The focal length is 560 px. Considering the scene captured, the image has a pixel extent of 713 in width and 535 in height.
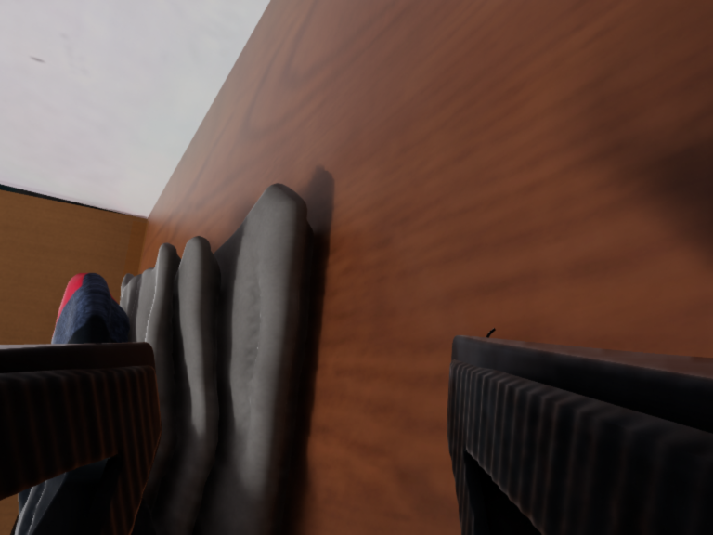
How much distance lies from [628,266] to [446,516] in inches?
3.34

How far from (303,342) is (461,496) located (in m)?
0.199

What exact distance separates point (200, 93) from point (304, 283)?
0.397 metres

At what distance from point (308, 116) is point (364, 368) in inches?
6.62

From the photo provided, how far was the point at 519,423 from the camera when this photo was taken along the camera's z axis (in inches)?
1.60

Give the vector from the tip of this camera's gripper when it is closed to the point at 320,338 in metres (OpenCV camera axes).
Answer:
(-0.009, 0.015, 0.171)

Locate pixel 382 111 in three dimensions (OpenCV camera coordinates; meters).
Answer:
(0.011, -0.066, 0.238)

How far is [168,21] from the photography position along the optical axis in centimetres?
48.8

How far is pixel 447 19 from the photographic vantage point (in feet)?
0.672

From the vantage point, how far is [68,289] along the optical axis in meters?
0.331

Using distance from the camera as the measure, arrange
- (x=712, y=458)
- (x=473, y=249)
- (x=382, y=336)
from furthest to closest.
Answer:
(x=382, y=336)
(x=473, y=249)
(x=712, y=458)

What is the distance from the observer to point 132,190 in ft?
2.732

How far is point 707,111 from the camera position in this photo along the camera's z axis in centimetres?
11.1

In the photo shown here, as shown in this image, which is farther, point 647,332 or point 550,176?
point 550,176

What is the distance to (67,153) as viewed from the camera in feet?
2.410

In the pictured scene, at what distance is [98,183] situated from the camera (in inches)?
32.12

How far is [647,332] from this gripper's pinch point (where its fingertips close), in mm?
75

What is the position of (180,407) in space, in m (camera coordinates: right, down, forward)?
(-0.081, 0.065, 0.258)

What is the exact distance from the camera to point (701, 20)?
11.6 cm

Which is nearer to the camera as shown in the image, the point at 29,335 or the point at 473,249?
the point at 473,249

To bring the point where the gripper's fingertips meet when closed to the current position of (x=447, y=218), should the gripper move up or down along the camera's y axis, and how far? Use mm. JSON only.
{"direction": "up", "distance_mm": 32}

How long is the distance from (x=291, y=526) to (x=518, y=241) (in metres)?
0.163

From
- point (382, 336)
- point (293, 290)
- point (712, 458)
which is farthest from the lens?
point (293, 290)

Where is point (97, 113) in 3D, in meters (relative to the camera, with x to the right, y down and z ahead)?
(-0.296, -0.175, 0.637)

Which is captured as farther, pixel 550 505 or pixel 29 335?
pixel 29 335

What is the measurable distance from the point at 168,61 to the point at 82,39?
77 mm

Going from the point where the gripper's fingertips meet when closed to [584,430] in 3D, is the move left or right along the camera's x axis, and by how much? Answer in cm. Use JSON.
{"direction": "right", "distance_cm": 1.9}
